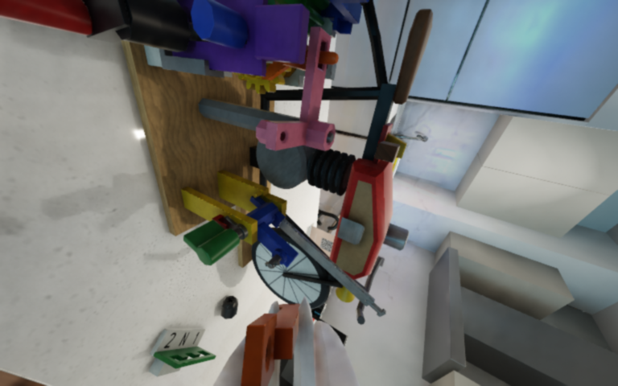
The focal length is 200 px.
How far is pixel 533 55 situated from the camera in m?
1.047

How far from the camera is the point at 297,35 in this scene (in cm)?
9.3

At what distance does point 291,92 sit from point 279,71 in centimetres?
7.5

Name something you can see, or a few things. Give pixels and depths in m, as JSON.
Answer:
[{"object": "bell crank", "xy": [314, 131], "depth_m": 0.160}, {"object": "blue cylinder", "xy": [222, 22], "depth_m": 0.092}, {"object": "orange bar", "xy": [273, 335], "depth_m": 0.067}, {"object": "gear shift gate", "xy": [167, 343], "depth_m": 0.291}]

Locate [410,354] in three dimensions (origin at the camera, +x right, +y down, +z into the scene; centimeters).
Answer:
(69.3, 109.9, 134.5)

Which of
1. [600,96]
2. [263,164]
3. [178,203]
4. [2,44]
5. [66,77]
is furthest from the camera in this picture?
[600,96]

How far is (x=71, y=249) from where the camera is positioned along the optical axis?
173 millimetres

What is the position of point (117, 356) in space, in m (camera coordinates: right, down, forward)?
(-0.235, 0.200, 0.241)

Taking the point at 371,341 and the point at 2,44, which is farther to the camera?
the point at 371,341

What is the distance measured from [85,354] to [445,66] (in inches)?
70.19

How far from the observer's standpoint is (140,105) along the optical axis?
0.177 metres

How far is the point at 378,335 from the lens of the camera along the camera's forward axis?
4.671ft

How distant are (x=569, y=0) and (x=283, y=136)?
5.543ft

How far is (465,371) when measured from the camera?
50.54 inches

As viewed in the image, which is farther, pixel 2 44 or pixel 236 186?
pixel 236 186

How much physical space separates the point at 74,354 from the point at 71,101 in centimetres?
24.6

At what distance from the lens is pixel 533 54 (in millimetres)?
1046

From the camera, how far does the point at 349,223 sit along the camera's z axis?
0.217 meters
